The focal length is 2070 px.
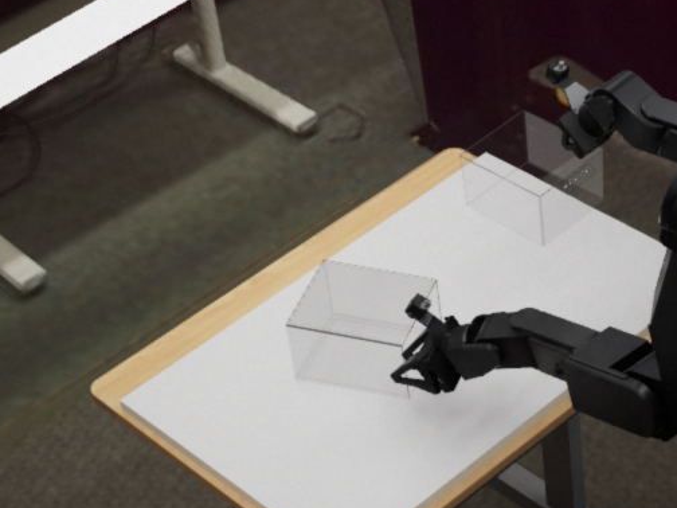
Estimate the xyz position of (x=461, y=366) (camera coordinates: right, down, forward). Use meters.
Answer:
(0.174, 0.159, 2.924)

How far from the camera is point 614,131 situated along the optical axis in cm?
301.7

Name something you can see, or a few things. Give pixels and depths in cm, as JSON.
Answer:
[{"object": "clear plastic container", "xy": [515, 195], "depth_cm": 306.0}]

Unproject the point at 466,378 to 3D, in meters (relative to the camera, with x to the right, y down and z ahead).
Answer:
(0.182, 0.176, 2.935)

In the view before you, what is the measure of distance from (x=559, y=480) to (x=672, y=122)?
99.2 centimetres

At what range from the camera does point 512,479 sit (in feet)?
12.660

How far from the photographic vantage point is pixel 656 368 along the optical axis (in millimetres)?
2644

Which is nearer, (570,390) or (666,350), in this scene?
(666,350)

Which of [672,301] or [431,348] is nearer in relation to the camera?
[672,301]

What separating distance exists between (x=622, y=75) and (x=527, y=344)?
0.426 m

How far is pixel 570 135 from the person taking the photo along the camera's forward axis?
303.8 centimetres

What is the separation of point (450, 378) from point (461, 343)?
66mm

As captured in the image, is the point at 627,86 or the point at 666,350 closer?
the point at 666,350

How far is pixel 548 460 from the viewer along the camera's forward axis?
12.180 feet

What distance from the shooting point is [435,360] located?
9.626 ft

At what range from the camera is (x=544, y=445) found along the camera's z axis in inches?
145.53

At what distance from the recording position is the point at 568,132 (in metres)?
3.037

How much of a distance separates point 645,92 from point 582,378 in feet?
1.577
